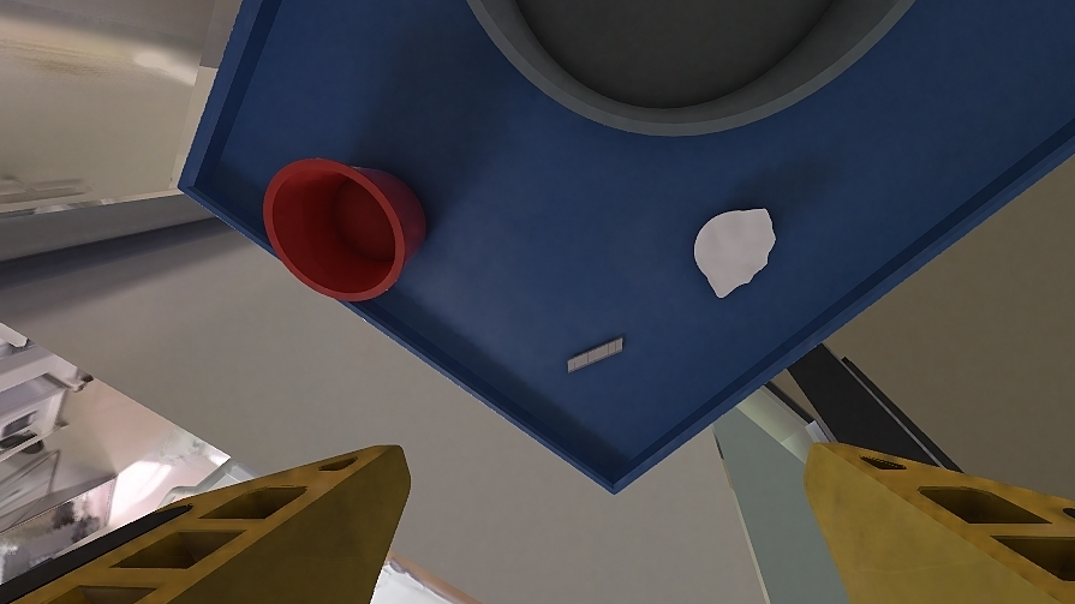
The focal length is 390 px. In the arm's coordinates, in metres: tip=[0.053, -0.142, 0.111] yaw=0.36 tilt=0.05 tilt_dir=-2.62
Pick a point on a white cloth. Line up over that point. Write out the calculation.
White cloth: pixel (735, 259)
Going straight down, the gripper lands at: (611, 264)
Gap right in the picture: about 0.064 m
Gap up in the picture: about 0.008 m
Picture right, in the arm's axes = (cos(yaw), sin(yaw)) = (cos(0.36), sin(0.36)) = (0.936, 0.352)
Picture up, in the arm's axes = (-sin(yaw), cos(yaw)) = (-0.352, 0.936)
Move = gap right * picture right + gap up * picture up = 0.064 * (0.936, 0.352) + 0.008 * (-0.352, 0.936) = (0.057, 0.030) m
New position = tip + move = (0.053, -0.142) + (0.057, 0.030) = (0.110, -0.112) m
Distance to move = sqrt(0.057^2 + 0.030^2) = 0.064 m
Lined up before moving (within 0.02 m)? 0.064 >= 0.02, so no
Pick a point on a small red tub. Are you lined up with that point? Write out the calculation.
Small red tub: pixel (324, 244)
Going straight down, the gripper lands at: (611, 264)
Gap right in the picture: about -0.162 m
Gap up in the picture: about 0.021 m
Picture right, in the arm's axes = (cos(yaw), sin(yaw)) = (cos(0.36), sin(0.36)) = (0.936, 0.352)
Picture up, in the arm's axes = (-sin(yaw), cos(yaw)) = (-0.352, 0.936)
Move = gap right * picture right + gap up * picture up = -0.162 * (0.936, 0.352) + 0.021 * (-0.352, 0.936) = (-0.159, -0.037) m
New position = tip + move = (0.053, -0.142) + (-0.159, -0.037) = (-0.106, -0.179) m
Distance to move = sqrt((-0.159)^2 + (-0.037)^2) = 0.163 m
Lined up (within 0.02 m)? 0.163 >= 0.02, so no
